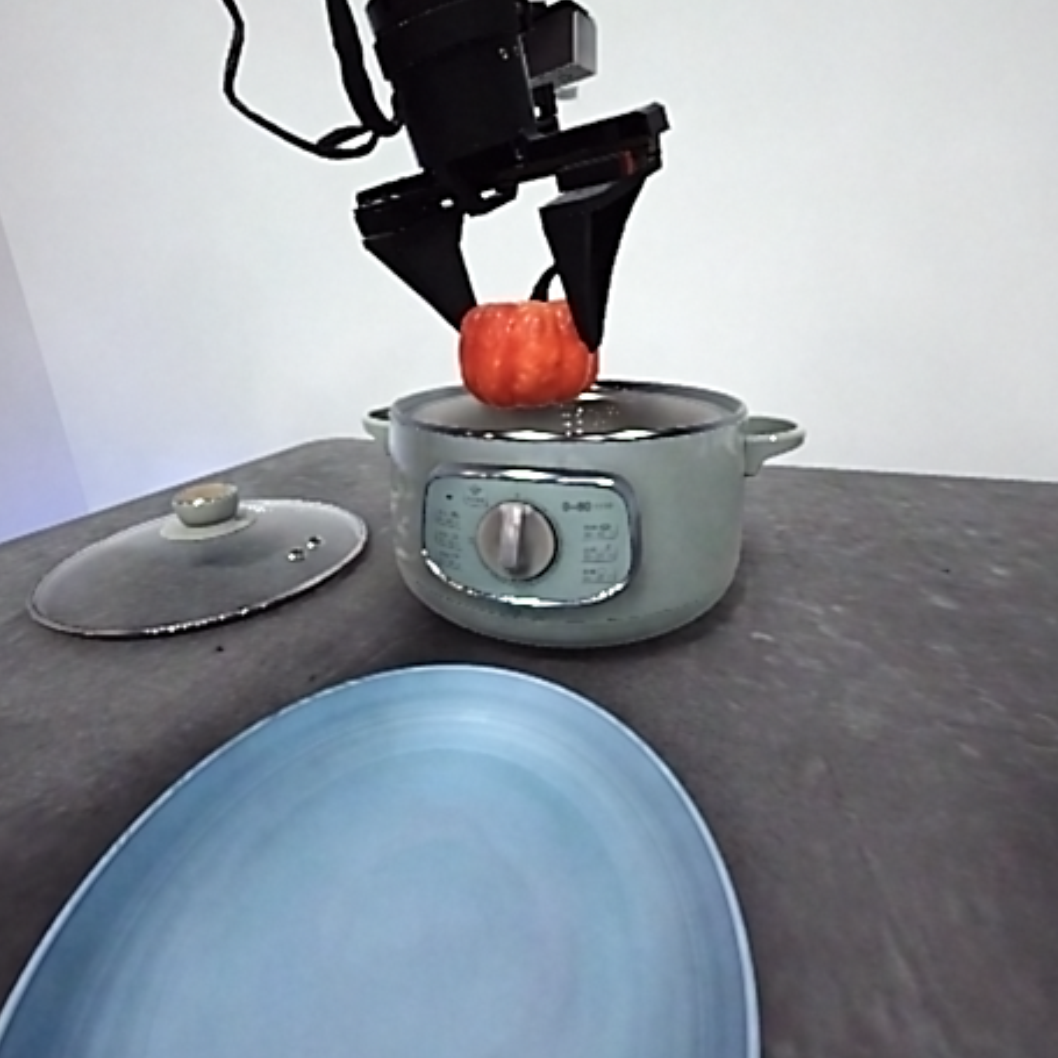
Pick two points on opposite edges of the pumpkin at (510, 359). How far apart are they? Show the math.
Actual span ≈ 6.3 cm
Endpoints: (465, 384), (574, 326)
Span in pixels = √((574 − 465)² + (384 − 326)²) = 123 px
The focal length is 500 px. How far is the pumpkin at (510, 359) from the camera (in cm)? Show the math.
Distance = focal length × actual span ÷ span in pixels = 500 × 6.3 ÷ 123 = 25.6 cm
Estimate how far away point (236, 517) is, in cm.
41.6
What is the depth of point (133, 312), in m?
0.93
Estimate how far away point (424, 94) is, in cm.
19.6
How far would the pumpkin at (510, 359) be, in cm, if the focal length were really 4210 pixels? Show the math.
Distance = focal length × actual span ÷ span in pixels = 4210 × 6.3 ÷ 123 = 215.6 cm
